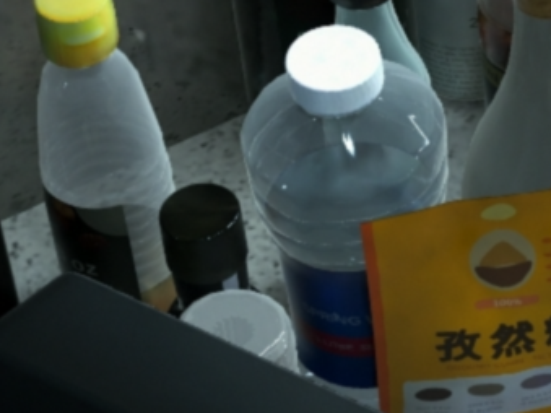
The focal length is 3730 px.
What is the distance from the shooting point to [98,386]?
3.243 feet

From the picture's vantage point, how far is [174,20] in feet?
5.80

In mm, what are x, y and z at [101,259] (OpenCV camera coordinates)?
(-79, 24, 1685)

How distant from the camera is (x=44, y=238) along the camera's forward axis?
1.79m

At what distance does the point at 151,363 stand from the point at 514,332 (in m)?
0.61

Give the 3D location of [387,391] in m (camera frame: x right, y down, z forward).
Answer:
(0.048, 0.080, 1.613)

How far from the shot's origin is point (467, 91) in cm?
181.1

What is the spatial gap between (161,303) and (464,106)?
0.20 meters

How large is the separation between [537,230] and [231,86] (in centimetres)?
29.9

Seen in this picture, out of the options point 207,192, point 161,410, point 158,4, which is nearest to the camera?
point 161,410

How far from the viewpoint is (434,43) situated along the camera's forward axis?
70.60 inches

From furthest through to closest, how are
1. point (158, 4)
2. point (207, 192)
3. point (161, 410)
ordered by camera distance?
point (158, 4) → point (207, 192) → point (161, 410)

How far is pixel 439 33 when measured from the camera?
1787 millimetres

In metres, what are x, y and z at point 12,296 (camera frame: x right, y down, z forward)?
(-0.116, 0.040, 1.649)

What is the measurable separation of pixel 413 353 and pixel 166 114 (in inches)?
10.28

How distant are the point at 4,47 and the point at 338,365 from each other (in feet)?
0.75

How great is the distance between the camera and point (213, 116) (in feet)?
5.98

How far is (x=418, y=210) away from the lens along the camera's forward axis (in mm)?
1540

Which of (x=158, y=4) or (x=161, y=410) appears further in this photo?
(x=158, y=4)

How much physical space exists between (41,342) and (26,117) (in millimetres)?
765

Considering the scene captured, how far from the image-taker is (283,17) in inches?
67.91

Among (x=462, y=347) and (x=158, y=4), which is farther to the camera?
(x=158, y=4)
